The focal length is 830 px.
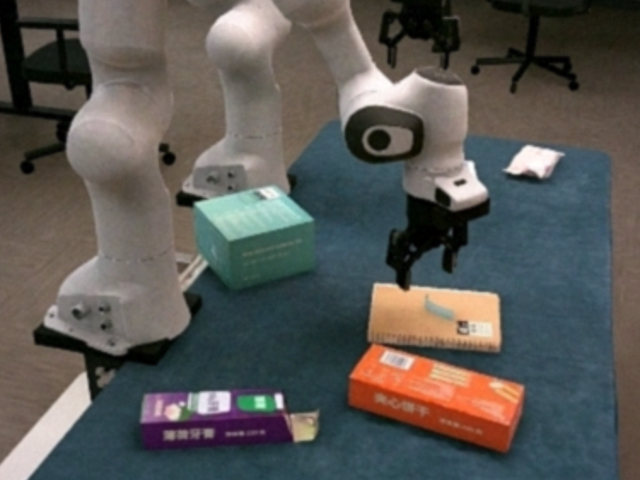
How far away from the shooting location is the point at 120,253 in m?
1.219

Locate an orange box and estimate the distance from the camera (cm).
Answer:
(376, 390), 114.8 cm

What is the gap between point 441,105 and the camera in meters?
1.131

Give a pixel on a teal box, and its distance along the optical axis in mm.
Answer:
(270, 229), 1426 mm

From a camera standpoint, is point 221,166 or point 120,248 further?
point 221,166

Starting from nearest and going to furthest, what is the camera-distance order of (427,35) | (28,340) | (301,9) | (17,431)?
(301,9)
(427,35)
(17,431)
(28,340)

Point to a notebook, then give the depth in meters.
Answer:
(475, 330), 1.323 meters

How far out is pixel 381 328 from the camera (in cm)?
132.7

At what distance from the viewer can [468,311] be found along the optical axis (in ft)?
4.494

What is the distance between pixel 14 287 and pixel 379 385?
6.604 feet

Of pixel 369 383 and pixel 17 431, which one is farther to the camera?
pixel 17 431

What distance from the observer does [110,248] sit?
1222 mm

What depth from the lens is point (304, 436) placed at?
3.691 feet

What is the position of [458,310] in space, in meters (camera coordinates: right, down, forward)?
(0.229, 0.116, 1.374)

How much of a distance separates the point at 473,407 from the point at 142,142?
557 mm

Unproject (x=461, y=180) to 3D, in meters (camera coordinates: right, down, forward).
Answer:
(0.203, -0.085, 1.181)

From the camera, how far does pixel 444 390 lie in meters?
1.135

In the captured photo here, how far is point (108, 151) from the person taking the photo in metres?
1.062

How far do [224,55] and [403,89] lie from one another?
1.547 feet

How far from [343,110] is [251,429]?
0.460m
